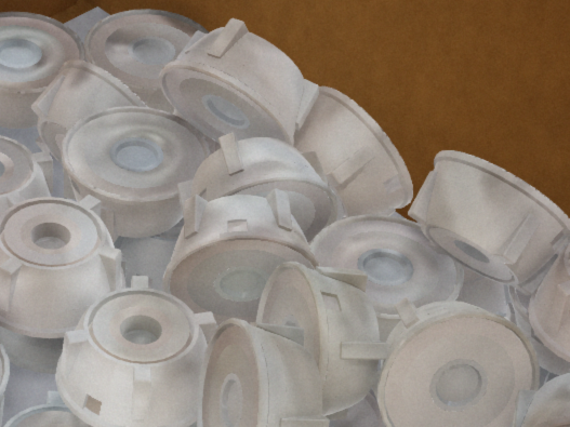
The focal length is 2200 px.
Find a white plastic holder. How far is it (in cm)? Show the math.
Pixel: (262, 82)
Edge pixels: (184, 47), (294, 132)
Apparent span = sqrt((294 - 184)^2 + (132 - 47)^2) = 139 px
Real span: about 3.5 cm
Distance from the camera = focal length * real span / apparent span = 2200 * 3.5 / 139 = 55.4 cm
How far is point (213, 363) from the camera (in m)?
0.507
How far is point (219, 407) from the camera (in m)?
0.503
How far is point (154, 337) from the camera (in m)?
0.518
